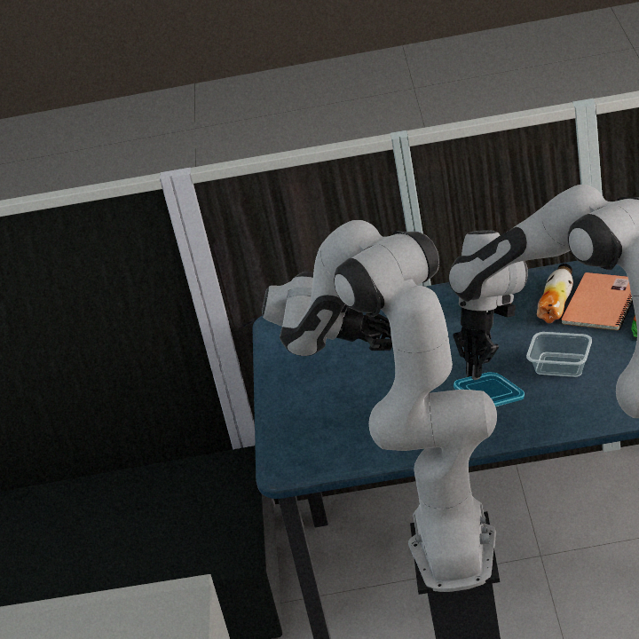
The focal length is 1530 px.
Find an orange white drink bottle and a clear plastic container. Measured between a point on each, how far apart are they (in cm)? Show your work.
Orange white drink bottle: at (557, 287), depth ≈ 384.5 cm
Clear plastic container: at (564, 351), depth ≈ 371.6 cm
Offset in the image plane ≈ 15.8 cm
Depth offset = 384.5 - 371.6 = 12.9 cm
Distance = √(offset in the image plane² + depth offset²) = √(15.8² + 12.9²) = 20.4 cm
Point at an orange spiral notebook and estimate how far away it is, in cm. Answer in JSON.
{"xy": [592, 298], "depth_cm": 386.6}
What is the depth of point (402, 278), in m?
2.935
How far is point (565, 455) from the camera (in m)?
4.495
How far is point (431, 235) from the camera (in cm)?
401.5
